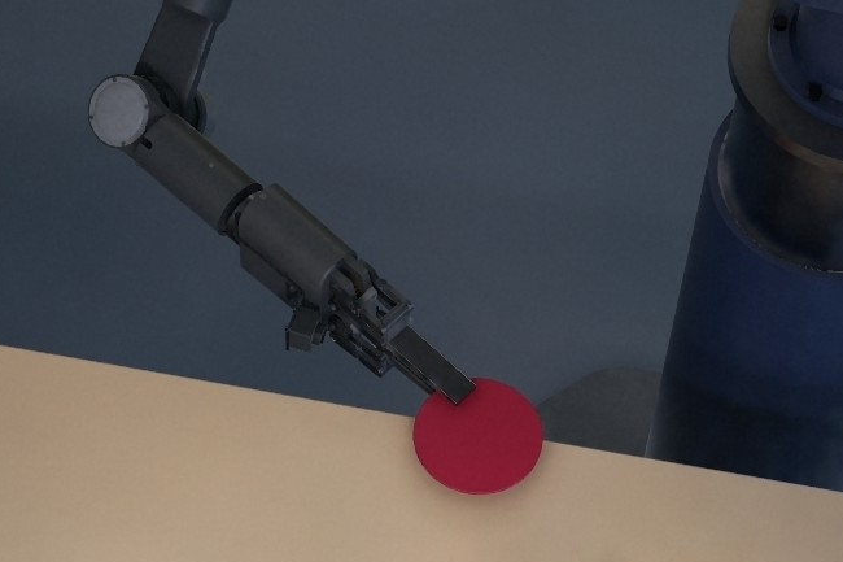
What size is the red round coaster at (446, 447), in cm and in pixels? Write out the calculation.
Real span ≈ 9.2 cm
Edges: (419, 460), (538, 414)
Apparent span = √((538 - 419)² + (460 - 414)²) = 128 px
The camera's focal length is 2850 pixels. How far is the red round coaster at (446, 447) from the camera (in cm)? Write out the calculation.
Depth = focal length · real span / apparent span = 2850 · 9.2 / 128 = 204.8 cm
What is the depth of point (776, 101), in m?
1.930
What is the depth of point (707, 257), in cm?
213.1
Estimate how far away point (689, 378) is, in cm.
227.3
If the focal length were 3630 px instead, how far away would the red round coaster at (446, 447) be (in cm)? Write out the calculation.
Depth = focal length · real span / apparent span = 3630 · 9.2 / 128 = 260.9 cm
